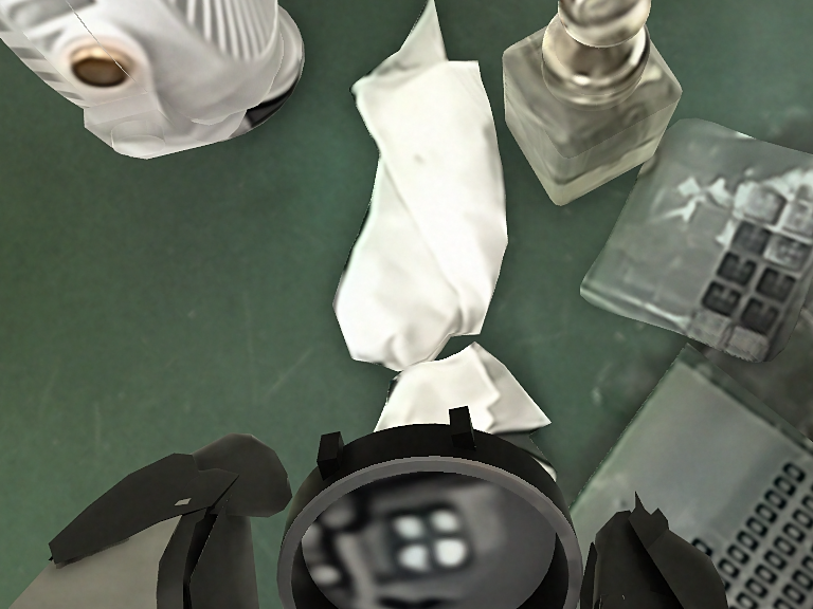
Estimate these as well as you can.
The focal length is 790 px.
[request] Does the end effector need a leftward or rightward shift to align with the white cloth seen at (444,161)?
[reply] Pretty sure it's right.
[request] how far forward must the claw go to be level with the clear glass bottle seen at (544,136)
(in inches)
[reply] 7.4 in.
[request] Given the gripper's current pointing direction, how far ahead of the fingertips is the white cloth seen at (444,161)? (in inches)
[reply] It's 9.3 in.
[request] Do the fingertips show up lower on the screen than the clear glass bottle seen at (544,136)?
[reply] Yep.
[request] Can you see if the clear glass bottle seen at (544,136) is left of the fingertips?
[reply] Nope
